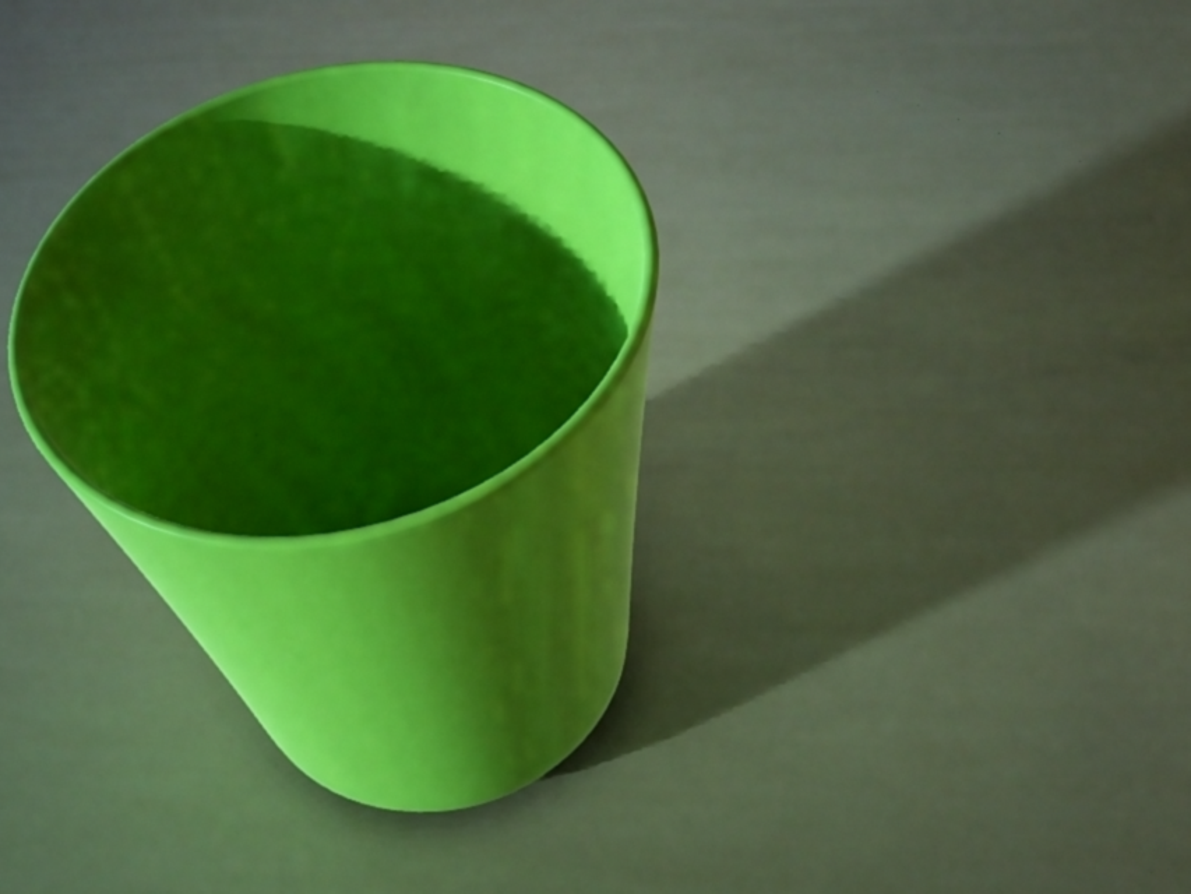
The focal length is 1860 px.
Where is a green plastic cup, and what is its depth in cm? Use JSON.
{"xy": [413, 402], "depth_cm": 28.0}
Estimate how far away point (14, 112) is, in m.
0.38
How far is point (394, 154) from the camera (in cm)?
24.9
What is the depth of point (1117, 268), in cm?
31.4
